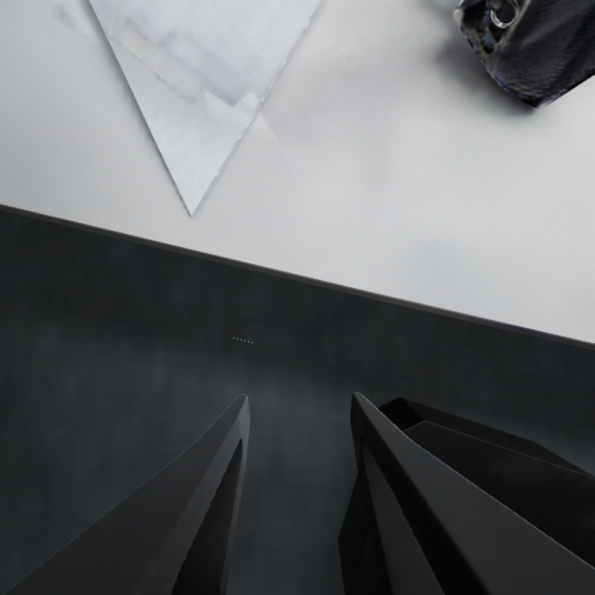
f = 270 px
Estimate depth: point (46, 189).
328 millimeters

What's the distance between point (46, 189) and point (142, 175)?
119 millimeters

So how far away from us is point (461, 262) in this picture?
303 millimeters

Measure how far point (403, 590) and point (311, 159) are from each other.
342 millimeters

Kindly provide the distance between point (439, 215) and point (461, 262).
59 millimeters

What's the camera depth reading for point (403, 590)?
68 millimeters

